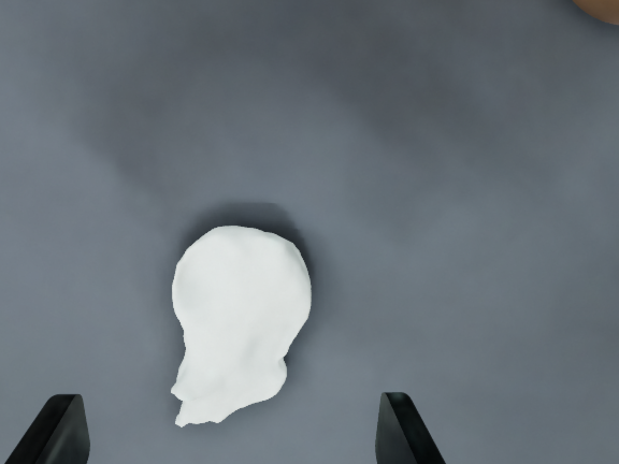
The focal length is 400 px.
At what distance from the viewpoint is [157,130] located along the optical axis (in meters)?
0.135

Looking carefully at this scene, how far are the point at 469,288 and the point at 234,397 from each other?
10.4 cm

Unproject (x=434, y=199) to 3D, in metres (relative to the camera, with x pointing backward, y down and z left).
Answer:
(-0.160, -0.013, -0.045)

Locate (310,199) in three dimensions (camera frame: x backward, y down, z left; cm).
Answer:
(-15.3, -1.3, 0.1)

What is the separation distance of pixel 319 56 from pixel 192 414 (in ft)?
0.471

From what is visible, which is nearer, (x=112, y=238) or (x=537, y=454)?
(x=112, y=238)

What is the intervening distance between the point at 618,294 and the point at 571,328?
22 millimetres

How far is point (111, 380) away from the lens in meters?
0.165

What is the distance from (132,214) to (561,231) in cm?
16.7

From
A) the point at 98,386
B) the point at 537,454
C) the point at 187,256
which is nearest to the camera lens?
the point at 187,256

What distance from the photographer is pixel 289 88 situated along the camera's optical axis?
5.45 inches

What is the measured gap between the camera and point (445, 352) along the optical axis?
184mm

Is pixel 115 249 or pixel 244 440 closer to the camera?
pixel 115 249

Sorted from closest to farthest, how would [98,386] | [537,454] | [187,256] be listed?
[187,256] → [98,386] → [537,454]

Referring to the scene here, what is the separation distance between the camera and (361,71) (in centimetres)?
14.1

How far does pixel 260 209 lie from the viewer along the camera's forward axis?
0.151m

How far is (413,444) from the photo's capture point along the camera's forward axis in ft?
0.303

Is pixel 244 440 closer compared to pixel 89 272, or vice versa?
pixel 89 272

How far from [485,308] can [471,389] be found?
3.9cm

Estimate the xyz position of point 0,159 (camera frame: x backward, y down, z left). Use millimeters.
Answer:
(-130, -26, 113)

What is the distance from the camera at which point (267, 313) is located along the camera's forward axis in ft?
0.492

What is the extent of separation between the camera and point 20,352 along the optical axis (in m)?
0.155

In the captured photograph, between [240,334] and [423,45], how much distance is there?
0.122 meters
